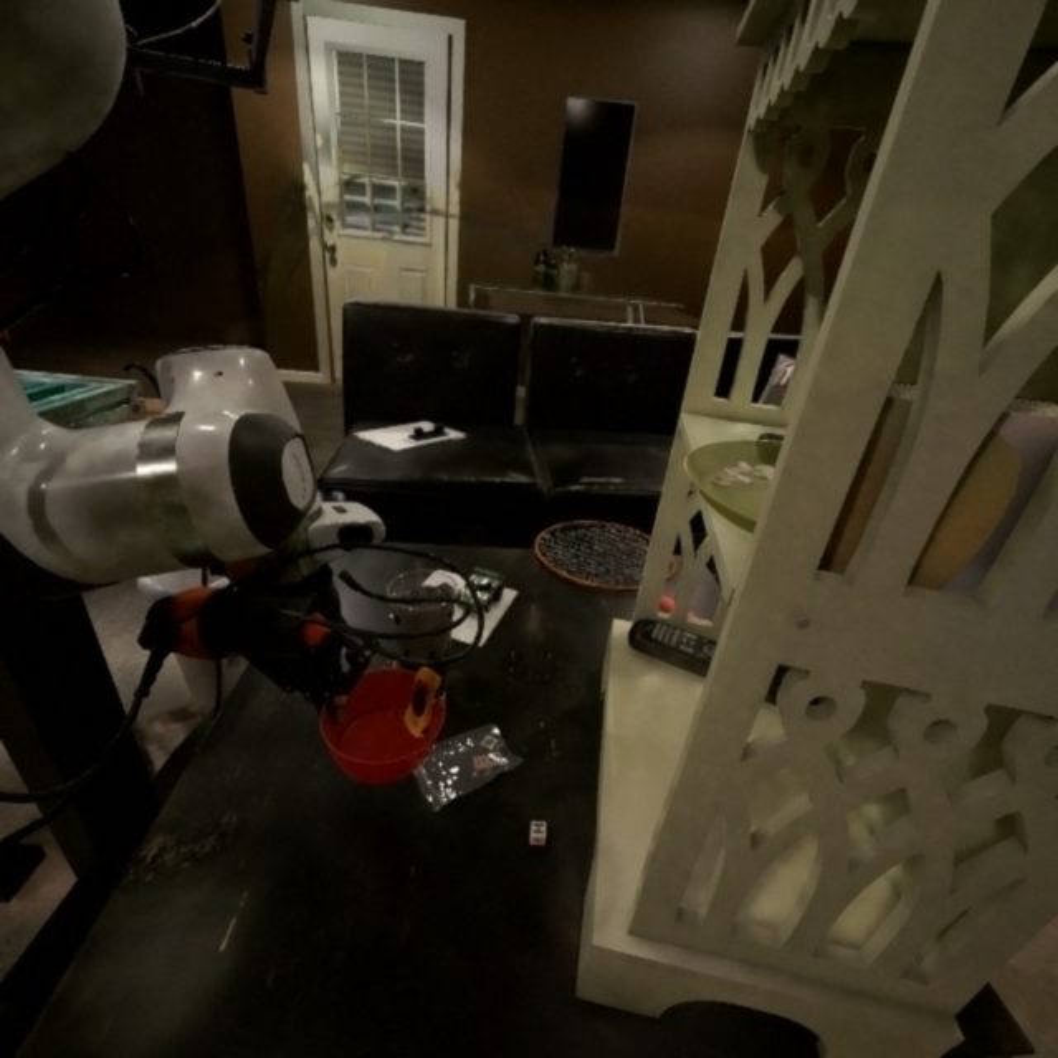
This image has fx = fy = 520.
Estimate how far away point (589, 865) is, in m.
0.530
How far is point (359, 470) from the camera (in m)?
1.427
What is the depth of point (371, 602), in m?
0.885
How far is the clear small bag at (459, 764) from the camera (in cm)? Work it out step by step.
Real size ≈ 10.9 cm
Opposite edges: (420, 786), (504, 740)
Size in pixels = sqrt((504 - 420)^2 + (786 - 740)^2) = 96 px
Depth = focal length * real size / size in pixels = 520 * 10.9 / 96 = 59.0 cm
